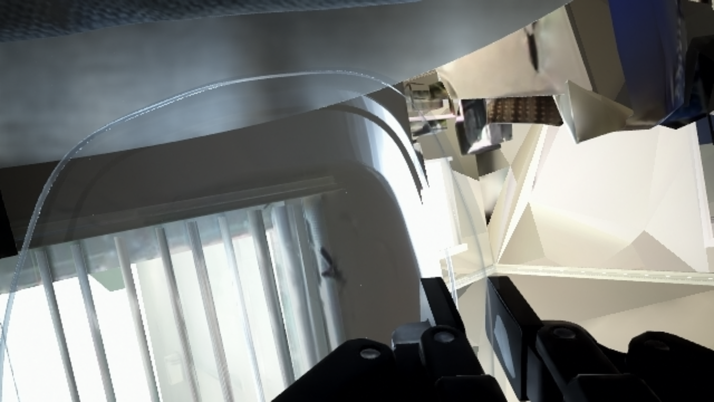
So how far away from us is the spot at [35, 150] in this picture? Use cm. 61.4 cm
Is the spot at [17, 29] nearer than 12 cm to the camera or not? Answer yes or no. no
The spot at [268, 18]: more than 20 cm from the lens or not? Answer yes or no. yes
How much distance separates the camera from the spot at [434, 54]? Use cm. 45.4 cm
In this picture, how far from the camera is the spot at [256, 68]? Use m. 0.395 m
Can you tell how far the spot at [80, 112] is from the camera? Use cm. 44.4 cm
